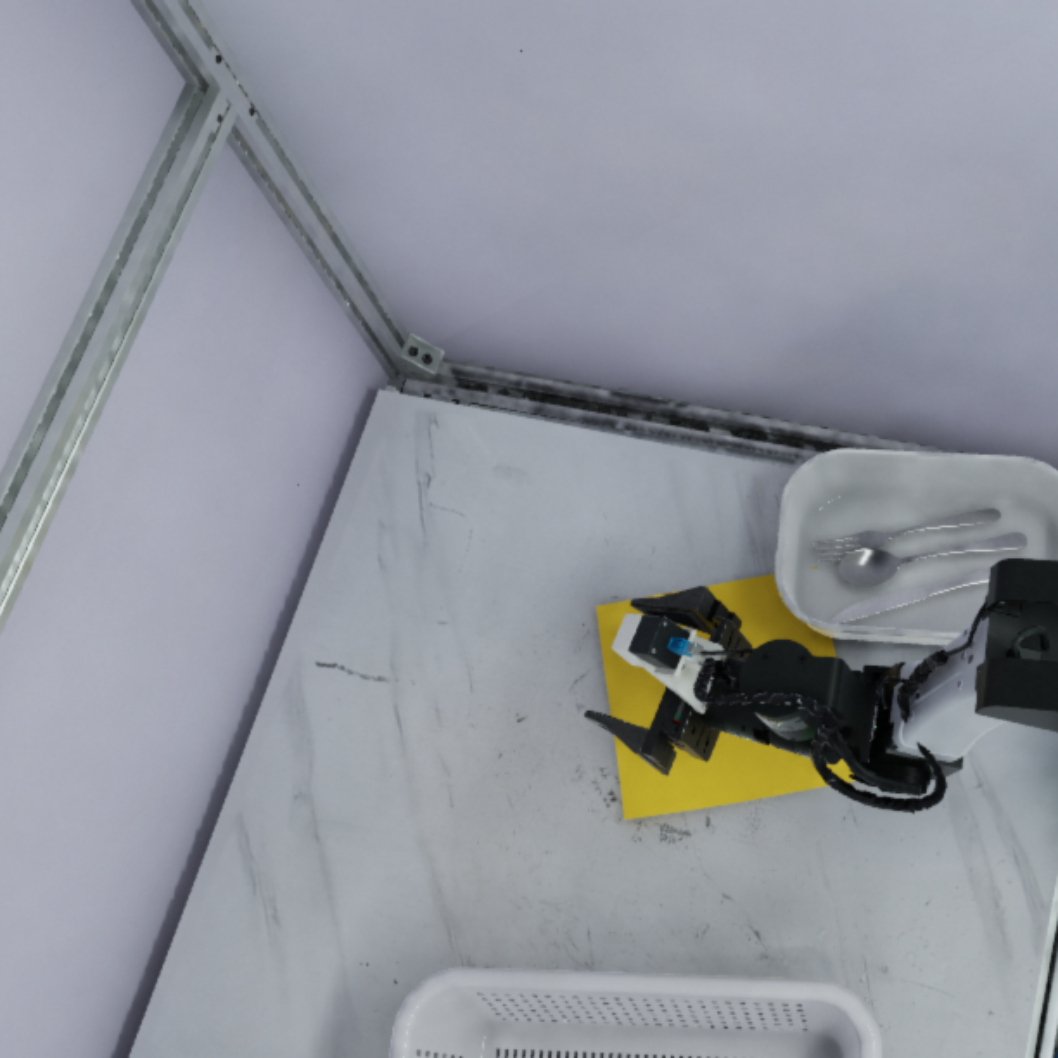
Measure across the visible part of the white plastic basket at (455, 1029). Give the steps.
Actual size: about 35.9 cm
Edges: (392, 1036), (879, 1036)
Apparent size = 879 - 392 = 487 px
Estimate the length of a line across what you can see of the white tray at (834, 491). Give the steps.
Actual size: about 16.7 cm
Edges: (925, 644), (934, 453)
Apparent size = sqrt((934 - 925)^2 + (644 - 453)^2) = 191 px
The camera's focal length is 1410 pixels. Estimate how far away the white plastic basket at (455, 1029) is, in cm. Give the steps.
Depth = focal length * actual size / apparent size = 1410 * 35.9 / 487 = 103.9 cm
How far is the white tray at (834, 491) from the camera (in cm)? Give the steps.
Depth = focal length * actual size / apparent size = 1410 * 16.7 / 191 = 123.3 cm
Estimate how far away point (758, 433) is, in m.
1.372
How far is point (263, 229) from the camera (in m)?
1.179
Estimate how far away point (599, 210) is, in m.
1.117
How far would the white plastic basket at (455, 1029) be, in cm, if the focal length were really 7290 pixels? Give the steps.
Depth = focal length * actual size / apparent size = 7290 * 35.9 / 487 = 537.4 cm
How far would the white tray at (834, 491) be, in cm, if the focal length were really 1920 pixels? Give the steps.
Depth = focal length * actual size / apparent size = 1920 * 16.7 / 191 = 167.9 cm
